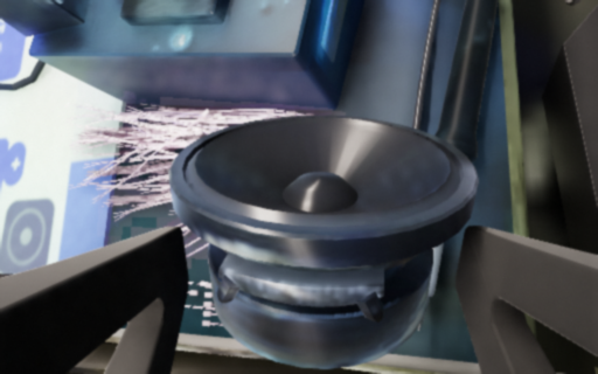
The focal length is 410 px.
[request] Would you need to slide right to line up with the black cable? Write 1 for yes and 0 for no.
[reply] 0
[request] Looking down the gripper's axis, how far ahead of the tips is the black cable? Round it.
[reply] 31 centimetres
